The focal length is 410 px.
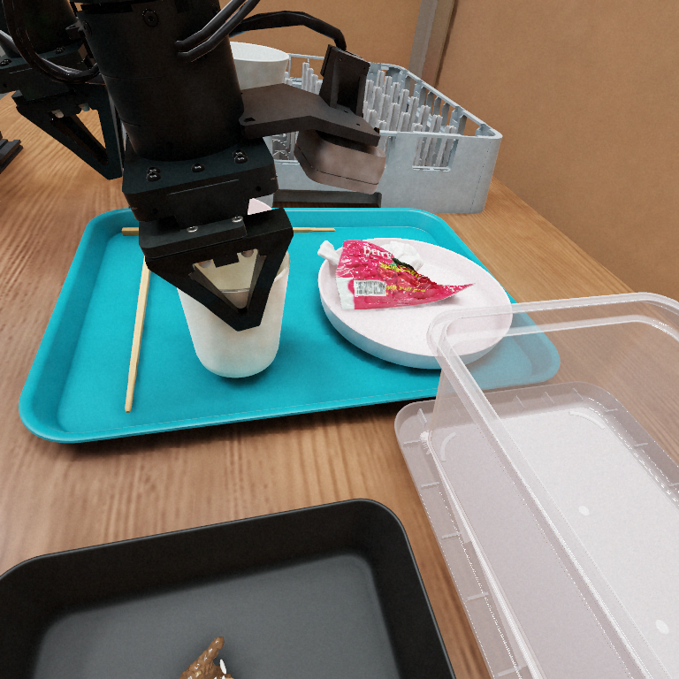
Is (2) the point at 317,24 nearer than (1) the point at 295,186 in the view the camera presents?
Yes

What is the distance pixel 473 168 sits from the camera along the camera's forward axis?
55.3 cm

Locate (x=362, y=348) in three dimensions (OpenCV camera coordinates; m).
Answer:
(0.019, 0.008, 0.342)

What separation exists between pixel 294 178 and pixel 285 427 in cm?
34.7

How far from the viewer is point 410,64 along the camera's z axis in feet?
3.037

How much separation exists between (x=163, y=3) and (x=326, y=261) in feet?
0.863

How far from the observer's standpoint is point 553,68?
582 mm

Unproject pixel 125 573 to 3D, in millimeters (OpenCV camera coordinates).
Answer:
(-100, 110, 190)

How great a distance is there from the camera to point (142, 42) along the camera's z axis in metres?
0.152

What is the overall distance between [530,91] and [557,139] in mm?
109

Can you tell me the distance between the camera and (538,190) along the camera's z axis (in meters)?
0.622

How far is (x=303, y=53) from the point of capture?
0.866 meters

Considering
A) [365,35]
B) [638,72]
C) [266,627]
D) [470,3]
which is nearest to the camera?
[266,627]

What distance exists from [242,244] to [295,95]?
8.5 centimetres

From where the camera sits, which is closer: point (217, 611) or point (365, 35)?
point (217, 611)

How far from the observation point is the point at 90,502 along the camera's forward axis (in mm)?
235

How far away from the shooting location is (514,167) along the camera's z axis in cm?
67.3
